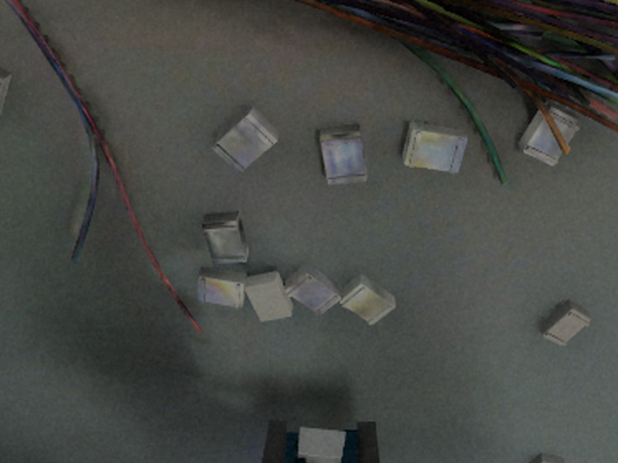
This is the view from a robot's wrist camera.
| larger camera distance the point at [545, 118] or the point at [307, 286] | point at [307, 286] |
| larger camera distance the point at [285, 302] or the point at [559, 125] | point at [285, 302] |
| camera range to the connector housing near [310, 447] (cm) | 10.0 |
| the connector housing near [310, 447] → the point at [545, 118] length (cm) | 7.0 |
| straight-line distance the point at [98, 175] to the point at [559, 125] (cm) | 7.5 |
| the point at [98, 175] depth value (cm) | 9.3 |
